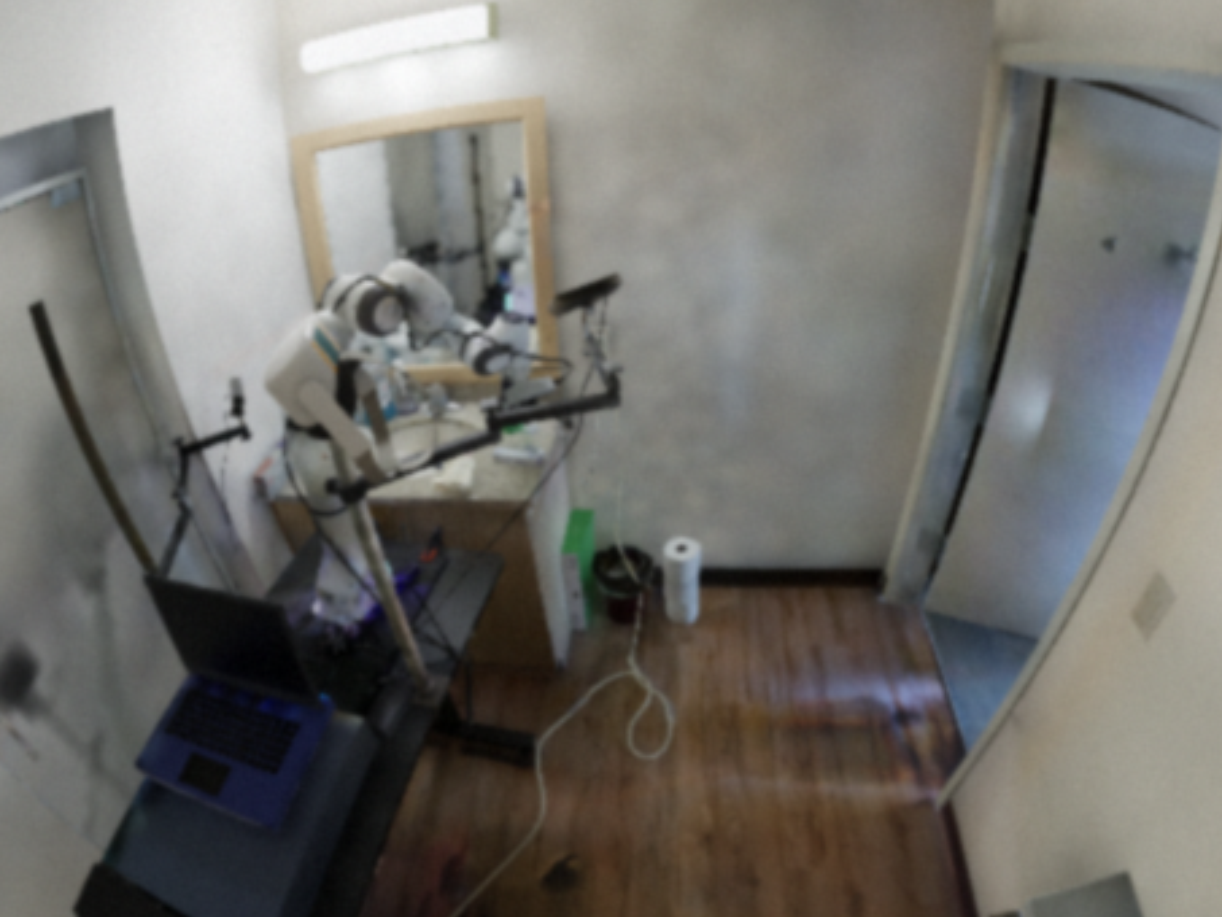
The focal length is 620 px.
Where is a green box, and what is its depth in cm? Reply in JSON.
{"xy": [573, 551], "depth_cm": 208.5}
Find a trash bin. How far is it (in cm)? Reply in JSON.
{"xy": [613, 565], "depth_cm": 234.8}
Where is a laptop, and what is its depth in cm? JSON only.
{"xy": [227, 753], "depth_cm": 80.7}
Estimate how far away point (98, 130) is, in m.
0.758
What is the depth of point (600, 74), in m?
1.412
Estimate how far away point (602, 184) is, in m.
1.611
